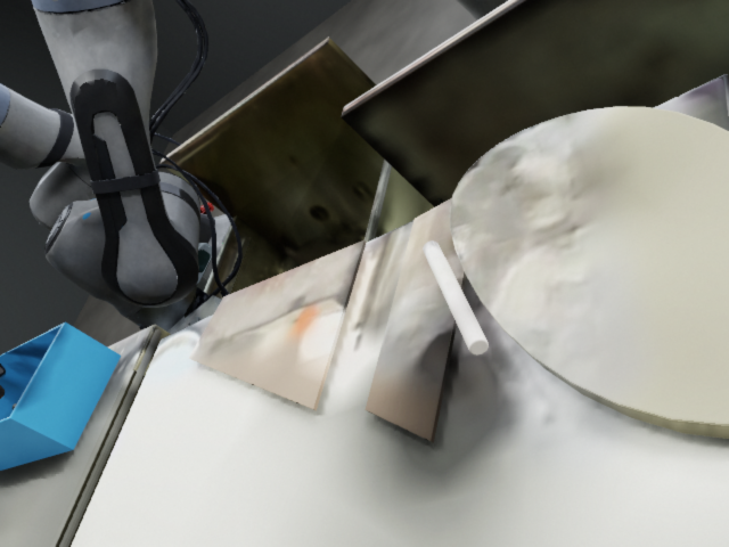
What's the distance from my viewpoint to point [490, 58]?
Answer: The depth is 695 millimetres.
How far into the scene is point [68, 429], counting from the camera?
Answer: About 562 millimetres from the camera.
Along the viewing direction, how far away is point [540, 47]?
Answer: Maybe 676 millimetres.
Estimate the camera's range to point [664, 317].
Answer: It's about 252 millimetres away.
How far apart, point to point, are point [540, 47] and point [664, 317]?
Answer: Somewhere around 479 millimetres.
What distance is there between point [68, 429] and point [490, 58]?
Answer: About 477 millimetres, straight-line.
